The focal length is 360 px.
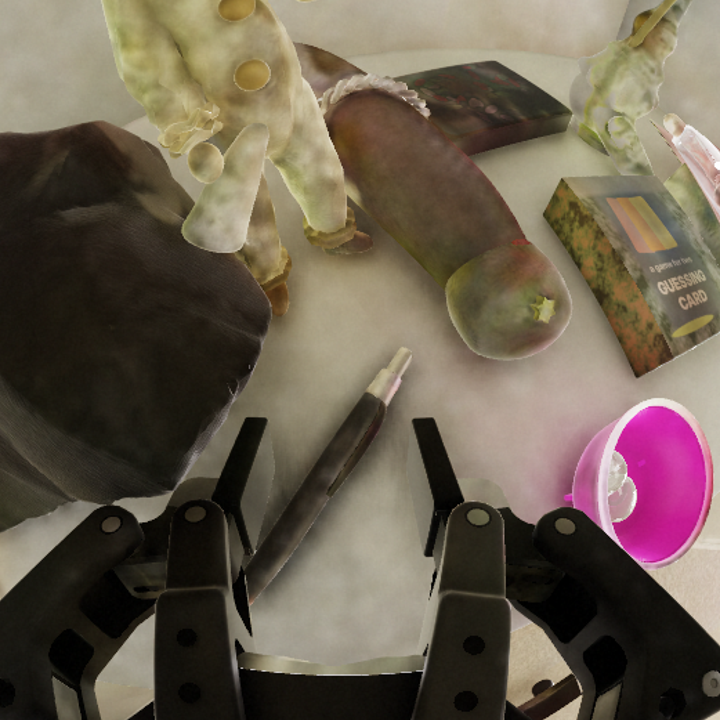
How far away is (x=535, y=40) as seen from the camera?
0.24 metres

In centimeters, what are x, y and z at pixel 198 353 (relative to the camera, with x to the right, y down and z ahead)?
(-3.4, -0.1, 7.1)

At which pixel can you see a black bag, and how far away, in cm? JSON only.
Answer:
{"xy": [73, 375], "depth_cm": 4.9}

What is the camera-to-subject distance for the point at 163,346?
6.3cm

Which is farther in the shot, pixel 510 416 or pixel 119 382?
pixel 510 416

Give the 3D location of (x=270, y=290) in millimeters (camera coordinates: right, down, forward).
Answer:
(-37, -28, 143)

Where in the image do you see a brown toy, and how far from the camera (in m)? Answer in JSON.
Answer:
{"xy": [518, 290], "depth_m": 0.104}

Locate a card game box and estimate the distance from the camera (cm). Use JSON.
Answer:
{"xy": [664, 253], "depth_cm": 12.5}

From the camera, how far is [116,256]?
6.9cm

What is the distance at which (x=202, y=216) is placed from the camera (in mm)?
82

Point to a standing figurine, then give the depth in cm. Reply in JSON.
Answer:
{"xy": [184, 29], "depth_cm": 4.8}

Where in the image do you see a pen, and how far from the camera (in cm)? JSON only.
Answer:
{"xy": [328, 484], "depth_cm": 11.7}

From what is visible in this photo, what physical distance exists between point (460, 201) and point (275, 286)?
77 millimetres

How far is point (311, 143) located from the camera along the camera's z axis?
9.5cm

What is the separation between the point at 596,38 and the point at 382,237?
0.41 m

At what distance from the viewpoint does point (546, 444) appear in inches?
5.02

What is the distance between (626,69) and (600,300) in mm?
161

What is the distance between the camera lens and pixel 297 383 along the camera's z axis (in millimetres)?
140

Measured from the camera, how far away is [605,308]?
0.468ft

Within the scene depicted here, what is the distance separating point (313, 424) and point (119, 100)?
31.6cm

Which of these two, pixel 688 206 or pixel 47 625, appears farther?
pixel 688 206

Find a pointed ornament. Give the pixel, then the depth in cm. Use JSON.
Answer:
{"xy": [612, 114], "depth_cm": 15.9}

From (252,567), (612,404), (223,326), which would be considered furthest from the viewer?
(612,404)
